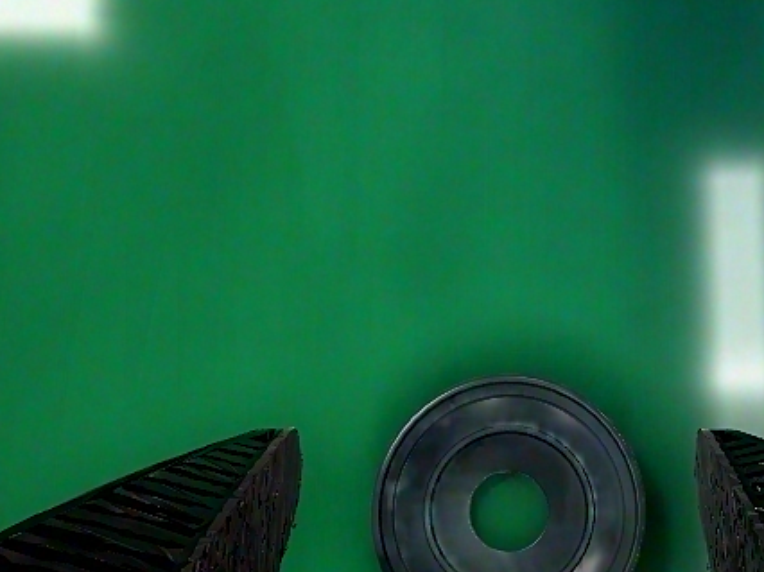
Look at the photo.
The point at (689, 565) sits on which side of the fingers, left or right?
=> Right
The point at (687, 499) is the target. How far do I shift sideways and vertically to align? No need to be exact. Spell it out.
=> Right: three centimetres; down: two centimetres
vertical gripper-frame offset to the point at (689, 565)? No need to be exact. Spell it out.
=> Down: three centimetres
What's the depth to the point at (687, 499)? No need to be exact. Spell it out.
=> Twenty centimetres
